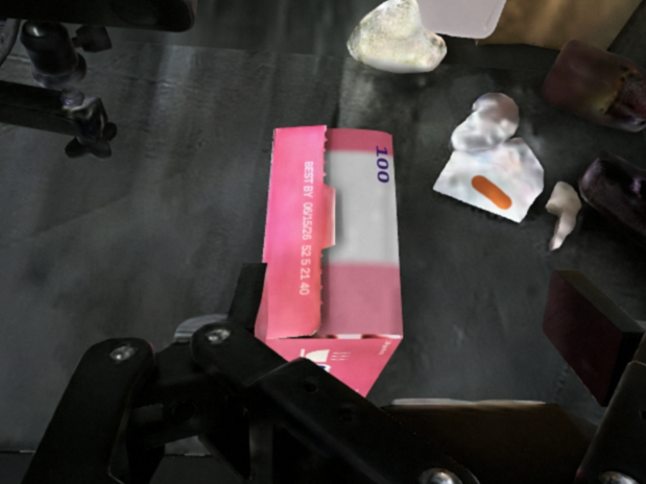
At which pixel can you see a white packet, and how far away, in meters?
(482, 147), 0.482 meters

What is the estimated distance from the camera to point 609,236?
0.46 meters

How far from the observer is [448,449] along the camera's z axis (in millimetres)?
87

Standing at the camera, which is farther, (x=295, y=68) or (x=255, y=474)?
(x=295, y=68)

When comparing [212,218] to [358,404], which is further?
[212,218]

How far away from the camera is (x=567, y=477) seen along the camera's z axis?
82 millimetres

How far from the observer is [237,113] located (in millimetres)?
492

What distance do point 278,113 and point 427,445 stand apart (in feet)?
1.47

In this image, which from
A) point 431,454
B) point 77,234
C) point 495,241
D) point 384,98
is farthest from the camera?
point 384,98

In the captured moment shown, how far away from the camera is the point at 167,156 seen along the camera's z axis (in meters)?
0.46

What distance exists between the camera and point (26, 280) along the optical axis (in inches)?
15.51

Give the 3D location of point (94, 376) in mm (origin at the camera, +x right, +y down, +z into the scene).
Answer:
(-43, 25, 98)

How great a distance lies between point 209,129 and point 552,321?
38.7cm

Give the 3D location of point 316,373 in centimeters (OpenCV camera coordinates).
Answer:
(-0.1, 2.4, 9.4)

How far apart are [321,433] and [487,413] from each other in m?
0.03

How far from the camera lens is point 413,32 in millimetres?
491

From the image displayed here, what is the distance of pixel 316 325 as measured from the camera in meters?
0.23

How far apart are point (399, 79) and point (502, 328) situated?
0.27 m
